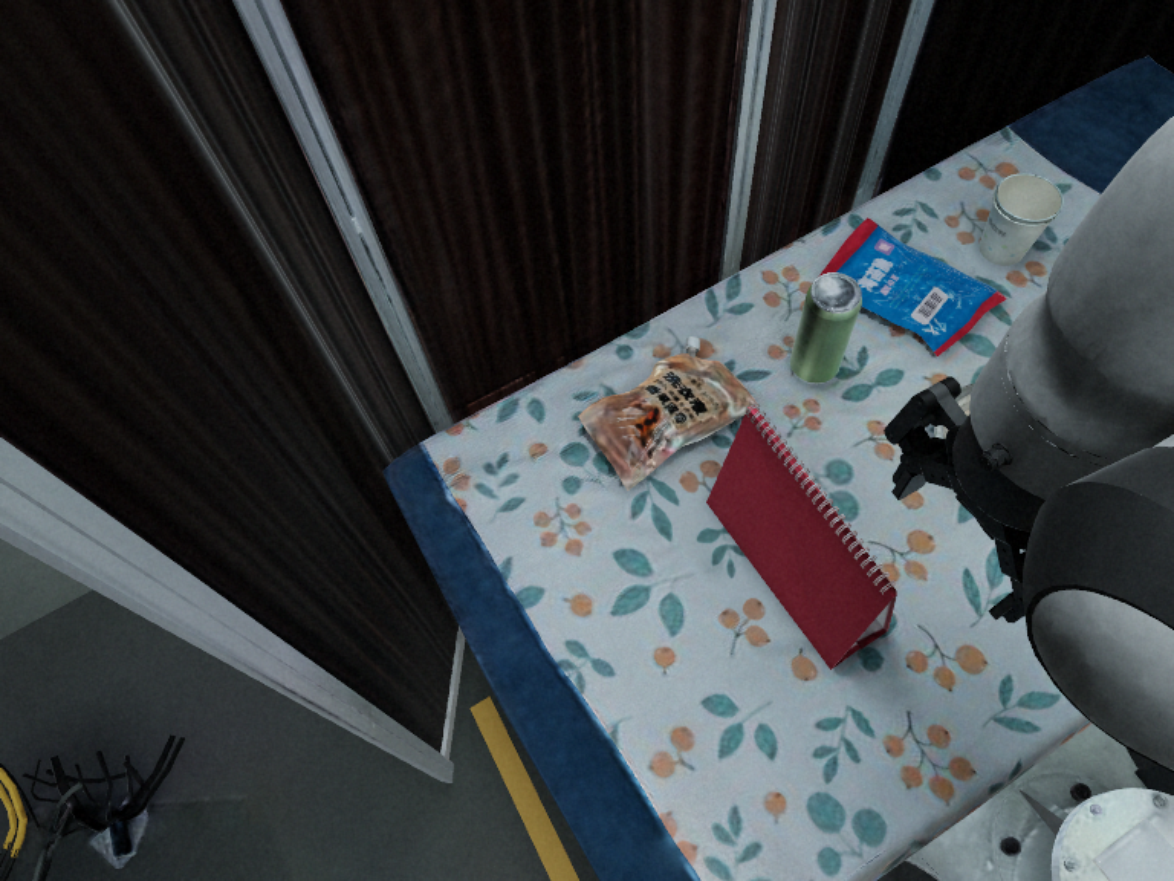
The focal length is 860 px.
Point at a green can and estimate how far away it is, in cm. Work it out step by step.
Position in the image: (829, 300)
Endpoints: (799, 319), (849, 336)
Size in the image = sqrt((849 - 799)**2 + (336 - 319)**2) = 53 px
Physical size ~ 5.3 cm
Depth = focal length * physical size / size in the image = 860 * 5.3 / 53 = 86.0 cm
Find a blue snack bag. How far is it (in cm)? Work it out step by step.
Position in the image: (879, 265)
Endpoints: (843, 242), (973, 327)
Size in the image = sqrt((973 - 843)**2 + (327 - 242)**2) = 155 px
Physical size ~ 18.0 cm
Depth = focal length * physical size / size in the image = 860 * 18.0 / 155 = 99.9 cm
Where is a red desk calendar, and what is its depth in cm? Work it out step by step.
Position in the image: (803, 574)
Endpoints: (729, 448), (873, 640)
Size in the image = sqrt((873 - 729)**2 + (640 - 448)**2) = 240 px
Physical size ~ 23.0 cm
Depth = focal length * physical size / size in the image = 860 * 23.0 / 240 = 82.4 cm
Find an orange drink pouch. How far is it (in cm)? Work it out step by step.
Position in the image: (659, 404)
Endpoints: (647, 379), (689, 443)
Size in the image = sqrt((689 - 647)**2 + (443 - 379)**2) = 77 px
Physical size ~ 8.8 cm
Depth = focal length * physical size / size in the image = 860 * 8.8 / 77 = 98.3 cm
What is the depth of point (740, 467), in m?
0.81
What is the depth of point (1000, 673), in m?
0.80
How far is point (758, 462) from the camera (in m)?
0.78
